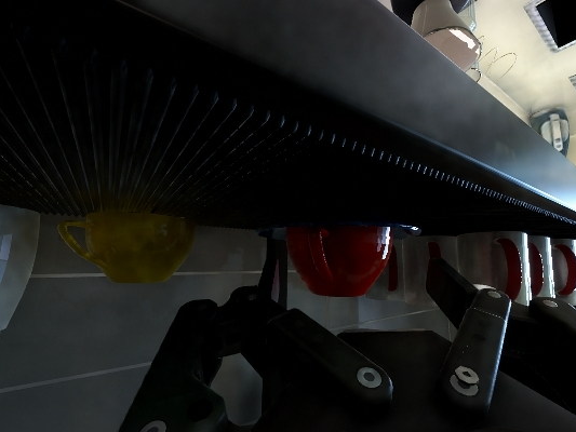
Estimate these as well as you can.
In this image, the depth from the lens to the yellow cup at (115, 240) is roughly 24.2 centimetres.
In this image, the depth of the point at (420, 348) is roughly 8.5 centimetres.
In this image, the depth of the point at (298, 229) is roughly 21.8 centimetres.
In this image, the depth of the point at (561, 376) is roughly 9.4 centimetres.
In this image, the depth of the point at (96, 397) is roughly 31.5 centimetres.
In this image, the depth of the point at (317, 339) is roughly 8.2 centimetres.
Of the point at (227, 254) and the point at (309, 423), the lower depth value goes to the point at (309, 423).
